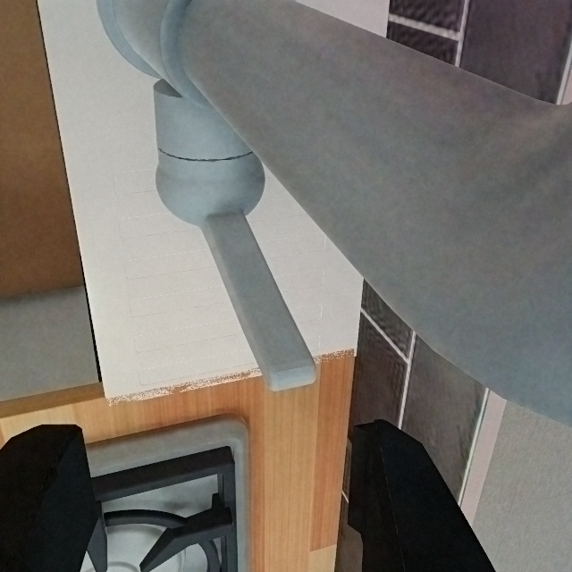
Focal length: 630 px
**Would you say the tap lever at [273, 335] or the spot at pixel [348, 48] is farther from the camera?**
Between the tap lever at [273, 335] and the spot at pixel [348, 48], the greater distance from the camera belongs to the tap lever at [273, 335].

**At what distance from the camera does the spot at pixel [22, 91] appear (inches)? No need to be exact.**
The spot at pixel [22, 91] is at a depth of 12in.

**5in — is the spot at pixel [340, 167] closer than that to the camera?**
yes

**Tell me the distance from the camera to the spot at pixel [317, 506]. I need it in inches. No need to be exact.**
The camera sees the spot at pixel [317, 506] at a depth of 14in.

